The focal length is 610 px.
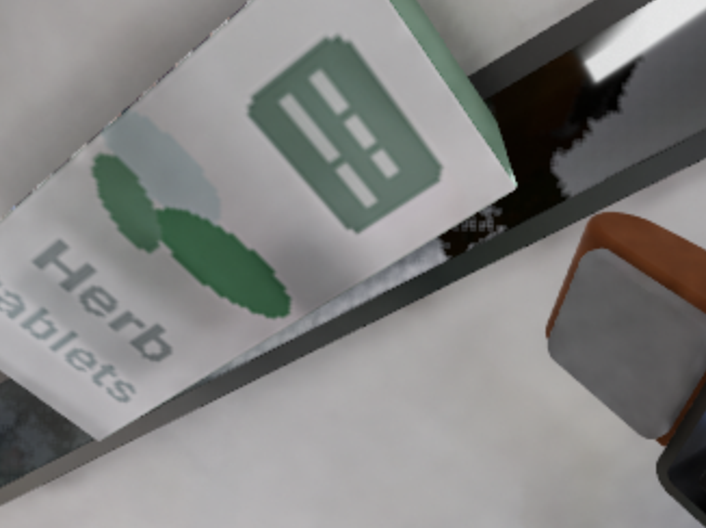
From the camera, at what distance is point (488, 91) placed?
0.481 feet

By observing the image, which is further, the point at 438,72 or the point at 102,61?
the point at 102,61

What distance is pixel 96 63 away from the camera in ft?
0.50

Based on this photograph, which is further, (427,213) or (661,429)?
(427,213)

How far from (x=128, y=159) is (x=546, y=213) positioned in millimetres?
104

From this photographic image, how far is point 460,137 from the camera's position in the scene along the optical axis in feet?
0.37

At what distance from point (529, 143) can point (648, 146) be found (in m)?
0.03

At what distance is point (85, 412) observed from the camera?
16.2cm

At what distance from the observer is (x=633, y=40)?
0.450ft

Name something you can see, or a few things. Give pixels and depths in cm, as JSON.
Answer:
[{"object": "green white box", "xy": [308, 191], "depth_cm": 12.3}]

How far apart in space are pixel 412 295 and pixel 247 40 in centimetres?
9.4

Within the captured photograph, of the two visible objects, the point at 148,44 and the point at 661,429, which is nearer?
the point at 661,429

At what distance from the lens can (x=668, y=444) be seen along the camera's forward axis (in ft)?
0.30

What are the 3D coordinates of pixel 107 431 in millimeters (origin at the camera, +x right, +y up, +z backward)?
(-64, -44, -166)

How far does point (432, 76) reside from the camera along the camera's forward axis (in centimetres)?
10.8

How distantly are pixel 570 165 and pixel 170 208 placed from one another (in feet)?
0.32

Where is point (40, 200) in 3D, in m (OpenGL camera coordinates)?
(-0.063, 0.013, -0.130)

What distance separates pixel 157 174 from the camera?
0.12 meters
